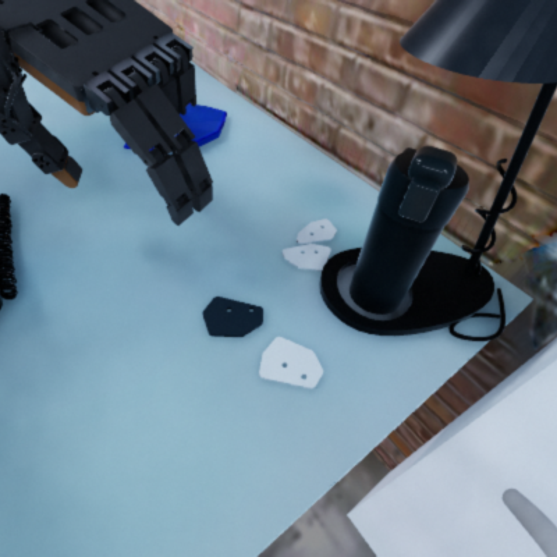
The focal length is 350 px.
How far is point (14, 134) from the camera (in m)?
0.350
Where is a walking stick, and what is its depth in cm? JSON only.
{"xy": [528, 518], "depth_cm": 37.4}
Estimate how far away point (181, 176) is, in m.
0.367
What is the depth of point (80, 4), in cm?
34.1
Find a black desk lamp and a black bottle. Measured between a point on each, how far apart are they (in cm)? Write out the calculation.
Black desk lamp: at (506, 29), depth ≈ 23.1 cm
Black bottle: at (394, 247), depth ≈ 35.9 cm
Difference in the image plane ≈ 13.5 cm
Depth difference = 35.9 - 23.1 = 12.8 cm
Total distance = √(difference in the image plane² + depth difference²) = √(13.5² + 12.8²) = 18.6 cm
